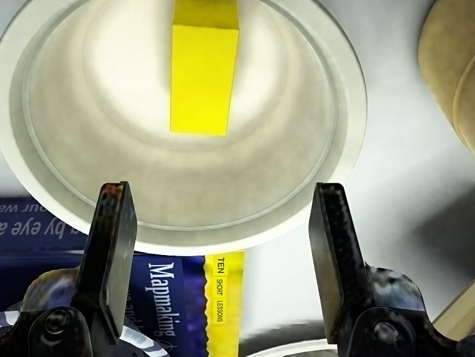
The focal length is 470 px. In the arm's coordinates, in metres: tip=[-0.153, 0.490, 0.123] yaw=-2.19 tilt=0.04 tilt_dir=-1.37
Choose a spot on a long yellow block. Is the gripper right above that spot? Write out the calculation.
Long yellow block: at (202, 70)
Going straight down, the gripper lands at: (217, 53)
Offset right in the picture ≈ -0.006 m
Offset up in the picture ≈ -0.008 m
Picture right, in the arm's axes = (cos(yaw), sin(yaw)) = (cos(-2.19), sin(-2.19)) = (-0.580, -0.814)
Picture up, in the arm's axes = (-sin(yaw), cos(yaw)) = (0.814, -0.580)
Move = offset right × picture right + offset up × picture up = -0.006 × (-0.580, -0.814) + (-0.008) × (0.814, -0.580) = (-0.003, 0.010) m
New position = tip + move = (-0.153, 0.490) + (-0.003, 0.010) = (-0.156, 0.500) m
Distance to move = √((-0.003)² + 0.010²) = 0.010 m
Lined up (within 0.02 m)? 0.010 < 0.02, so yes
